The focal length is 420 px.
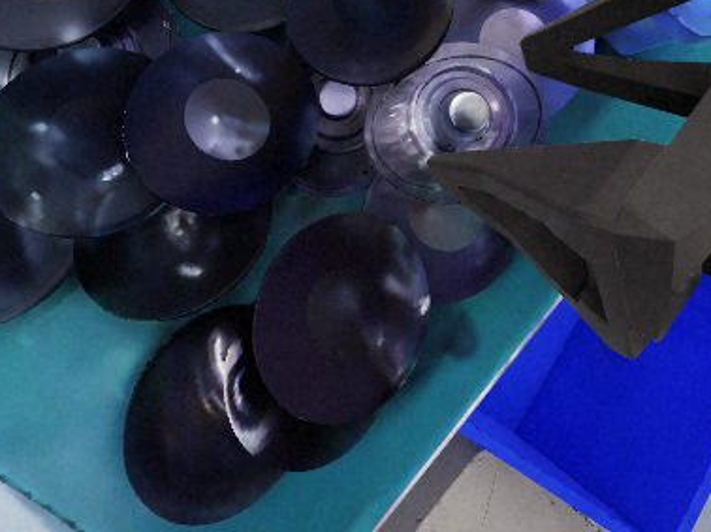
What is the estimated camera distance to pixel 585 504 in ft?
1.998

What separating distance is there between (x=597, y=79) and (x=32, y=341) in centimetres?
23.6

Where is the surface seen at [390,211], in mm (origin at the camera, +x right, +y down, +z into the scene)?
(11, -26, 178)

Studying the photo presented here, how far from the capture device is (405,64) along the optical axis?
0.170 metres

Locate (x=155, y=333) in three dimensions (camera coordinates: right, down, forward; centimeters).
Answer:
(-8.7, 2.6, 17.2)

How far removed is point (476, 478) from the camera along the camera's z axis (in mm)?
675

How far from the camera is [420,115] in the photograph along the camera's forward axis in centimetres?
17.2

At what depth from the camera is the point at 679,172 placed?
3.15 inches

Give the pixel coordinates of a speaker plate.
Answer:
[450, 245]

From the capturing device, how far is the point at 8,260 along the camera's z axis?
5.73 inches

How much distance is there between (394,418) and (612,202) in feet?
0.462

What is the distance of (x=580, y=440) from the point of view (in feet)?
2.713

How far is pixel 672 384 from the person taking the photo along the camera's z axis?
2.455 ft

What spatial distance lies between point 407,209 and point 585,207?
9.9 cm
